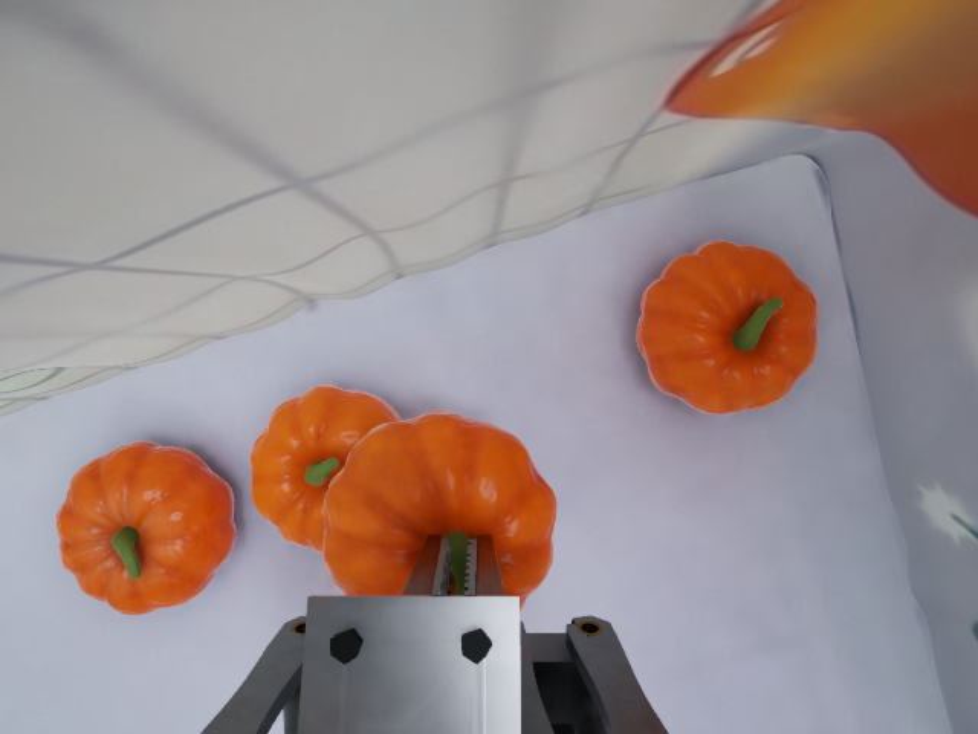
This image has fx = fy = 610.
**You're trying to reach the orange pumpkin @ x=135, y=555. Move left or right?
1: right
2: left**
2

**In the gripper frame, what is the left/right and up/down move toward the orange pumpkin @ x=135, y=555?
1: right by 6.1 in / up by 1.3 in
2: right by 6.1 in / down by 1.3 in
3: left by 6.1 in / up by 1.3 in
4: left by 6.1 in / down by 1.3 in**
4

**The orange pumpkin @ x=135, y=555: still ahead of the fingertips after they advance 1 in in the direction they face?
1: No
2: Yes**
2

